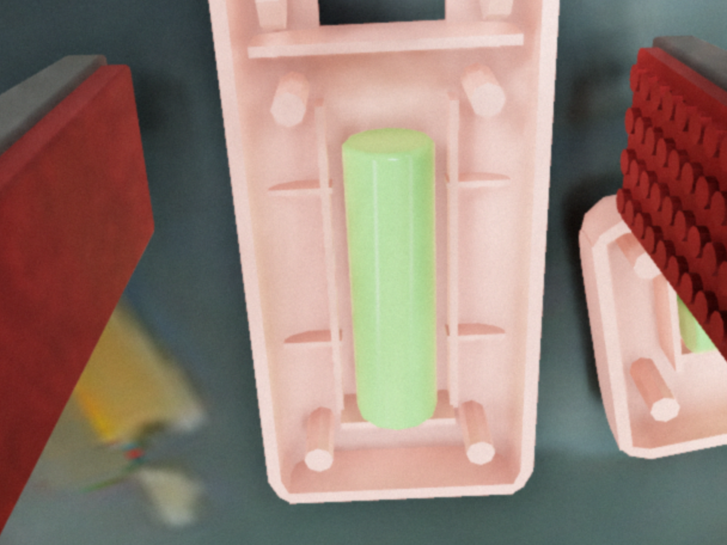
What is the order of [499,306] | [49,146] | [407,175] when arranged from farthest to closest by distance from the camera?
[499,306] > [407,175] > [49,146]

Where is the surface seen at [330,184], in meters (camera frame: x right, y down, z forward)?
(-0.005, -0.014, 0.134)

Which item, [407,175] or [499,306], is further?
[499,306]

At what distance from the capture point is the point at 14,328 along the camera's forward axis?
0.064 meters

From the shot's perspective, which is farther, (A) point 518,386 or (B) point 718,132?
(A) point 518,386

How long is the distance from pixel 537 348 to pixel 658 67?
55mm

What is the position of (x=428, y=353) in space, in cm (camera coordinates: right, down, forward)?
(1.1, 1.3, 13.9)

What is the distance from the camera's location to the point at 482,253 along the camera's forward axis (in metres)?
0.143

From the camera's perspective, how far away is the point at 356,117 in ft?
0.436

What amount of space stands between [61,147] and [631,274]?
0.102 meters

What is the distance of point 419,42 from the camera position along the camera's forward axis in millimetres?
117

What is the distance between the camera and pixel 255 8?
0.123 m

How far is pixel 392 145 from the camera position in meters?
0.125

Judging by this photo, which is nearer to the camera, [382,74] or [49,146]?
[49,146]

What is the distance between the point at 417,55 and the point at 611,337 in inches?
2.12

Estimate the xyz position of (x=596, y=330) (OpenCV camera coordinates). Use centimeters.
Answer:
(3.9, 1.0, 14.2)

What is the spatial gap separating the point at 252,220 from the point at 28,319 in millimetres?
63

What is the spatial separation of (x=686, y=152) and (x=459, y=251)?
0.060 metres

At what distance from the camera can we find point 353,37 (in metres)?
0.120

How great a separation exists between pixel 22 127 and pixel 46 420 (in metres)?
0.026

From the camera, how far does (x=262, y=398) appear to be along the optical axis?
140 mm

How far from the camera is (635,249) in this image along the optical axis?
0.132 meters

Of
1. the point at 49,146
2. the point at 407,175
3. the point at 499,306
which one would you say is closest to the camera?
the point at 49,146
